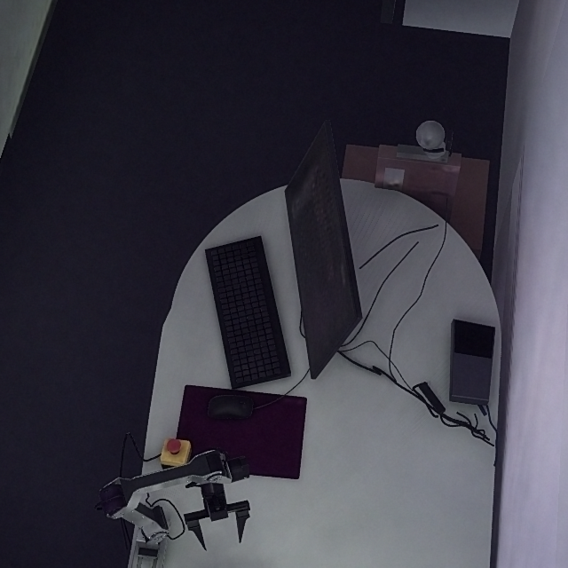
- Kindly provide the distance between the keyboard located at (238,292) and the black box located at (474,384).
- about 0.74 metres
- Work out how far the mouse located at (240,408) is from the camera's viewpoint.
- about 3.87 metres
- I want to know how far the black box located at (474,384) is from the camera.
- about 3.90 metres
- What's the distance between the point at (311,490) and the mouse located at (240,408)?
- about 0.31 metres
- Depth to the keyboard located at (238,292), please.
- about 4.07 metres
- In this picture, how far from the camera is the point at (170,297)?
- about 4.92 metres
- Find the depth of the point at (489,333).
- about 3.97 metres
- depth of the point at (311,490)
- about 3.79 metres
